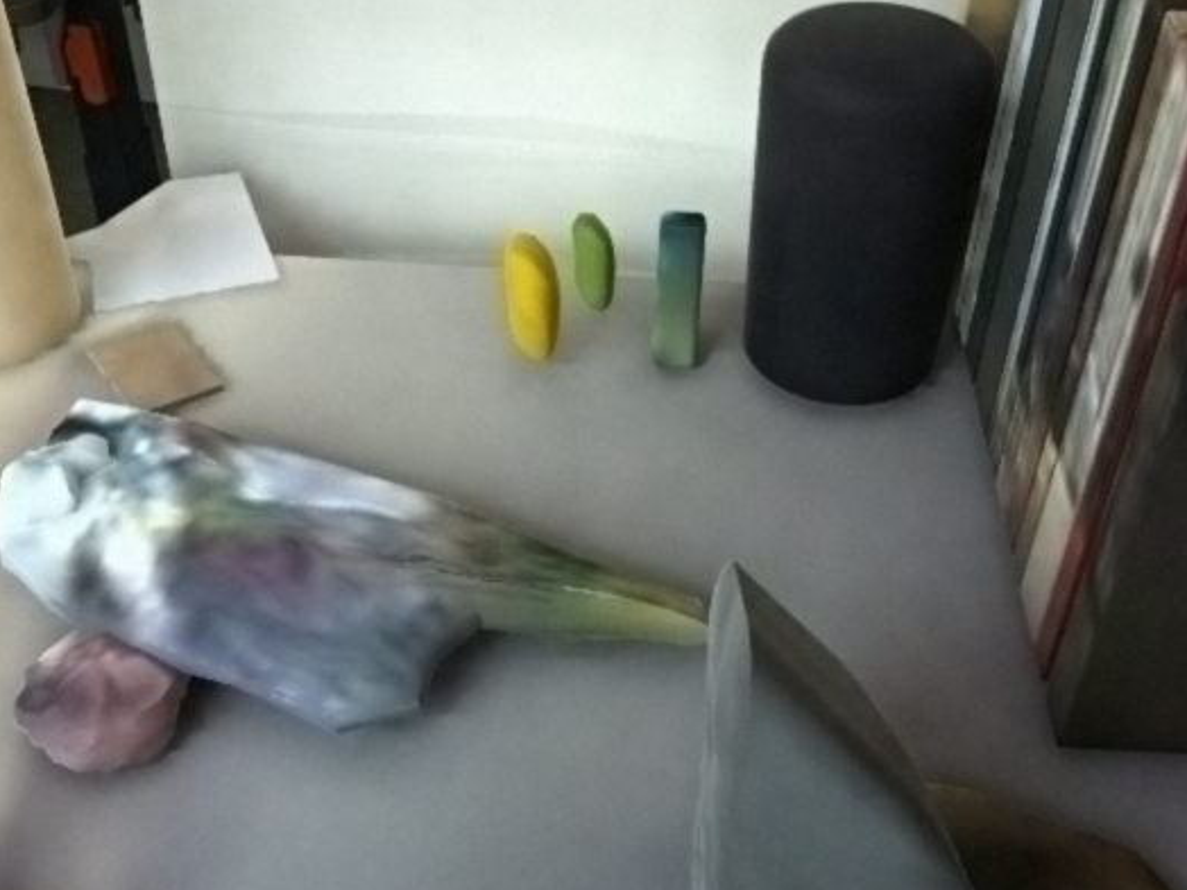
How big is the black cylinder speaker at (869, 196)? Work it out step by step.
Real span ~ 18.8 cm
Edge pixels: (853, 405), (884, 2)
Span in pixels = sqrt((884 - 853)**2 + (405 - 2)**2) = 404 px
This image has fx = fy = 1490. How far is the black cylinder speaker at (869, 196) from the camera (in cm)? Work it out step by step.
Depth = focal length * real span / span in pixels = 1490 * 18.8 / 404 = 69.3 cm
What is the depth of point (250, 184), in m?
0.91
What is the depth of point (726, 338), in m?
0.78
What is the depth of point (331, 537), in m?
0.60
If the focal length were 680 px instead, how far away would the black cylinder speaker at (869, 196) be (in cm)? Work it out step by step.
Depth = focal length * real span / span in pixels = 680 * 18.8 / 404 = 31.6 cm
